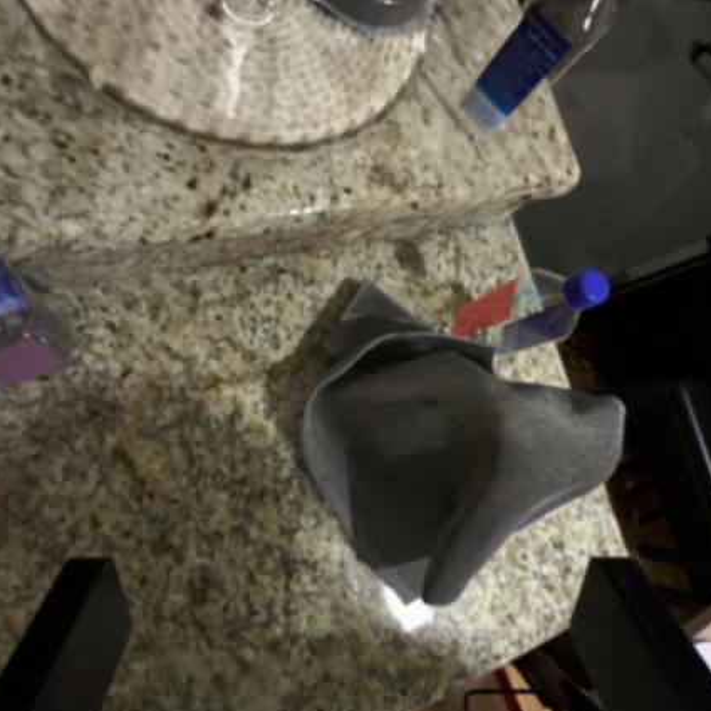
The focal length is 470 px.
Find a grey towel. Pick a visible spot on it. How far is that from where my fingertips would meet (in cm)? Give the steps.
Where the fingertips would meet: at (348, 532), depth ≈ 10.1 cm
Grey towel: at (438, 508), depth ≈ 46.7 cm
Forward = object depth − fingertip depth = 46.7 − 10.1 = 36.6 cm
Right of the fingertips ≈ 10.5 cm
Down from the fingertips ≈ 12.2 cm
Total distance = √(forward² + right² + down²) = √(36.6² + 10.5² + 12.2²) = 40.0 cm
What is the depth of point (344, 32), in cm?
44.0
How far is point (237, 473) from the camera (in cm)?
44.3
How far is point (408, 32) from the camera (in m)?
0.47
